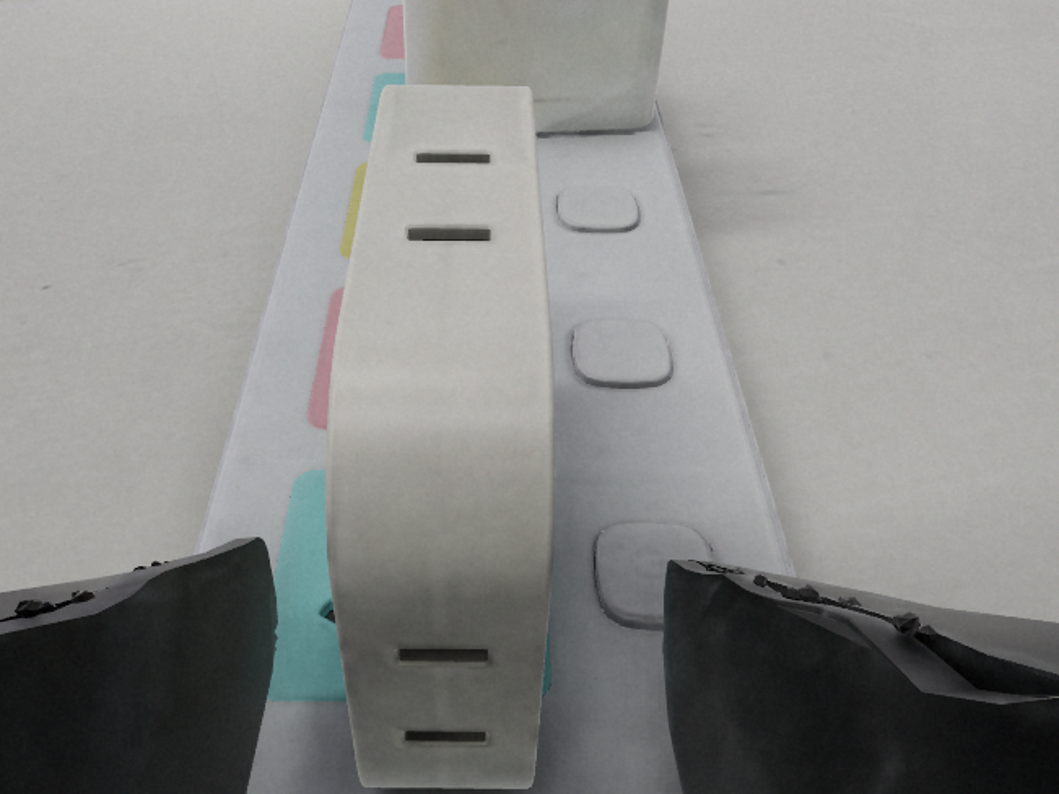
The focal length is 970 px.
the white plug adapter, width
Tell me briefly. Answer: Something like 1.6 cm.
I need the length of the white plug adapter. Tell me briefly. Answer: It's about 6.7 cm long.
